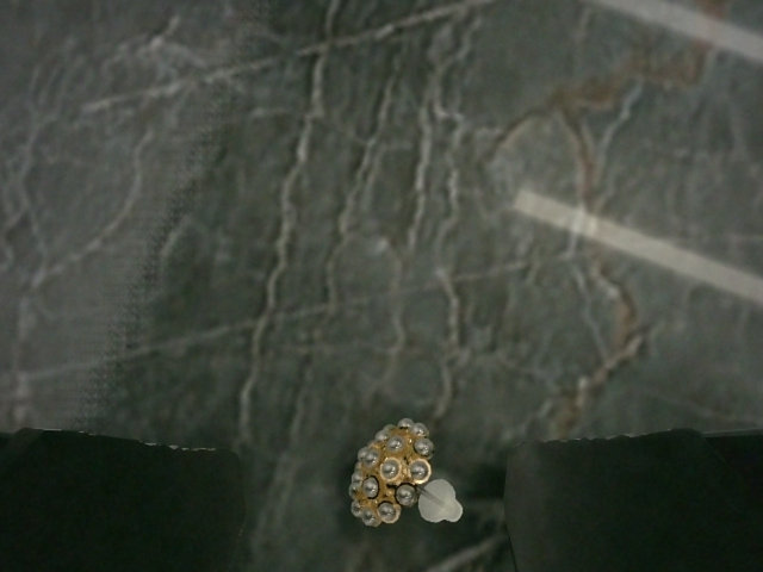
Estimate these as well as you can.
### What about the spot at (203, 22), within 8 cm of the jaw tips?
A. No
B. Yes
B.

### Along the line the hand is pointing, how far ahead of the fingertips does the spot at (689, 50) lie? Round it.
4 cm

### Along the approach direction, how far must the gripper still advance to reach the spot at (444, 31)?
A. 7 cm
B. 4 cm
B.

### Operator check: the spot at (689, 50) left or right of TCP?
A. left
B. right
B.

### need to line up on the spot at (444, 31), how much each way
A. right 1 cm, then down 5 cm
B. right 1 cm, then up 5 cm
B.

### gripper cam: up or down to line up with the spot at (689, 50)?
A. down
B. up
B.

